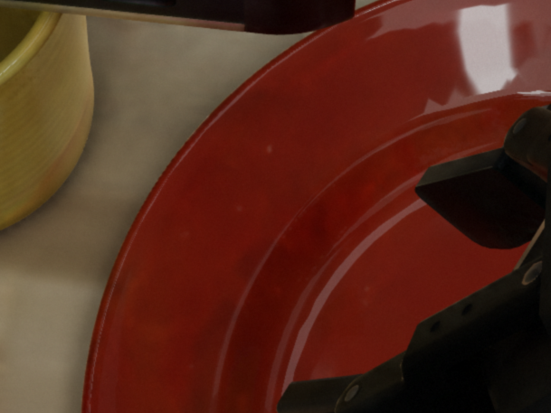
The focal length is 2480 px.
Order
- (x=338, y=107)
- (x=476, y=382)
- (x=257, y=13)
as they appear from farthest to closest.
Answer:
(x=338, y=107), (x=257, y=13), (x=476, y=382)

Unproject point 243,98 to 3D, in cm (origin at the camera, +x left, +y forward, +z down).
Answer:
(0.8, 65.9, -2.9)

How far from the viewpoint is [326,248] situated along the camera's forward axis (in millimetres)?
665

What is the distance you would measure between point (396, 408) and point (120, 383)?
188 mm

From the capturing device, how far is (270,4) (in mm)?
565

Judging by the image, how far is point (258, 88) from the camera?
66.0cm

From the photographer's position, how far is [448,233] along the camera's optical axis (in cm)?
67.0

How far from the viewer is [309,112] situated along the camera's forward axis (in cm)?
66.3

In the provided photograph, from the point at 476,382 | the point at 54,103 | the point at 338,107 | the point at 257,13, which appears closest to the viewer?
the point at 476,382

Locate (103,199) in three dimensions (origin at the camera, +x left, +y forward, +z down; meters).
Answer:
(0.047, 0.677, -0.002)

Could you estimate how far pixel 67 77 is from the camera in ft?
2.035

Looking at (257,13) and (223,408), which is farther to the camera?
(223,408)

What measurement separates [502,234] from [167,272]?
0.147 meters

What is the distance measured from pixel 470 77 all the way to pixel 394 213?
42mm

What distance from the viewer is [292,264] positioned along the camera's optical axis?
660mm

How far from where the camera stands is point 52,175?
661 mm

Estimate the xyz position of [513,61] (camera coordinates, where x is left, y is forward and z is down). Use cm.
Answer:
(-6.4, 67.1, -3.9)

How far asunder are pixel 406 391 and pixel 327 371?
20.4 cm

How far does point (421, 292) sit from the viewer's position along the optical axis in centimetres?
66.4

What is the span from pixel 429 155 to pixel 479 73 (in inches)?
1.02

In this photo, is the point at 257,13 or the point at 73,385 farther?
the point at 73,385

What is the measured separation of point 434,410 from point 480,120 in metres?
0.227

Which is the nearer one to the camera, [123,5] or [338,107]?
[123,5]
